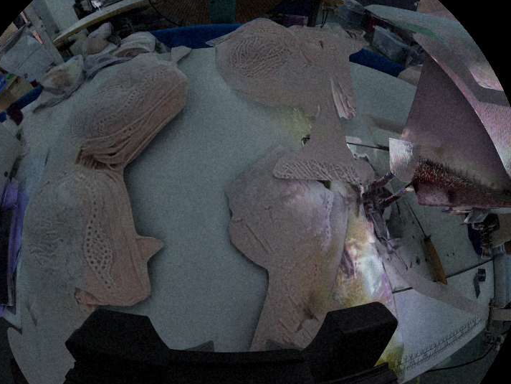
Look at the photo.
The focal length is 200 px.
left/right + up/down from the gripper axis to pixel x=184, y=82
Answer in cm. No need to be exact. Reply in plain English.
To center pixel x=184, y=82 on the tool axis, the gripper moves 6cm to the left and 23cm up.
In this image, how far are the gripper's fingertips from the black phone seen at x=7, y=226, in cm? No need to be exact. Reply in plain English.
About 38cm straight-line.
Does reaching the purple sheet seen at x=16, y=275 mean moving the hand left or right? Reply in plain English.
Should be left.
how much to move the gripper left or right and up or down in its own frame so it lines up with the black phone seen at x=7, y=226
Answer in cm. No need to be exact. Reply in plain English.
Aligning the claw with the black phone seen at x=7, y=226 in the gripper's own frame takes 37cm to the left and 7cm up.
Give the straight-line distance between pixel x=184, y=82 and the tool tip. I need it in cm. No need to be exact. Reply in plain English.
Pixel x=184, y=82 is 27cm away.
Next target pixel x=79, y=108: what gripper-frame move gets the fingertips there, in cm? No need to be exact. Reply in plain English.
21cm to the left, 22cm up and 11cm forward to reach pixel x=79, y=108.
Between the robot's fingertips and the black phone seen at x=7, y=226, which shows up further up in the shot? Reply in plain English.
In the shot, the black phone seen at x=7, y=226 appears further up.
